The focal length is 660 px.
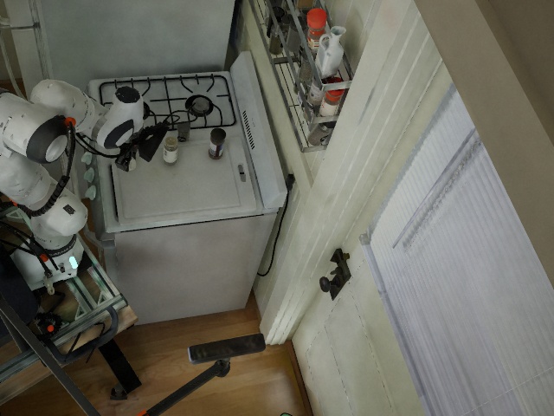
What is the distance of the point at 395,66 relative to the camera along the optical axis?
4.490 ft

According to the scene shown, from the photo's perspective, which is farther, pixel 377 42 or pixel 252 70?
pixel 252 70

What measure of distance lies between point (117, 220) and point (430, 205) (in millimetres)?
1049

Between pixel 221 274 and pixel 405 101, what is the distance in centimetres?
133.1

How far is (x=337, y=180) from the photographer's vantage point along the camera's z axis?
68.83 inches

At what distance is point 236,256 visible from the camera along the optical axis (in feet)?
8.152

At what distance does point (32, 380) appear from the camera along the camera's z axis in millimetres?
1894

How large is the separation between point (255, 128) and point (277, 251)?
0.505m

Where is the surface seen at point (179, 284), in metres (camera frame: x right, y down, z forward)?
(-0.382, 0.300, 2.600)

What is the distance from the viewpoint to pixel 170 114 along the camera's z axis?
2060 mm

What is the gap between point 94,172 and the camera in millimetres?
2233

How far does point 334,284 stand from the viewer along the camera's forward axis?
2.217m

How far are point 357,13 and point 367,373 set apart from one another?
45.30 inches

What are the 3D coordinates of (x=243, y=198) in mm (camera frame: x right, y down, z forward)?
(-109, -30, 2175)

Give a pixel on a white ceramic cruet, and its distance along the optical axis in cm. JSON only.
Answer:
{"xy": [332, 46], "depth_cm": 148.1}

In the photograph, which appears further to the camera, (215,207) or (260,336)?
(215,207)

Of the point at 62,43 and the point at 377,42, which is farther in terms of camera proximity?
the point at 62,43

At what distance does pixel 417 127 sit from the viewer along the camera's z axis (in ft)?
5.045
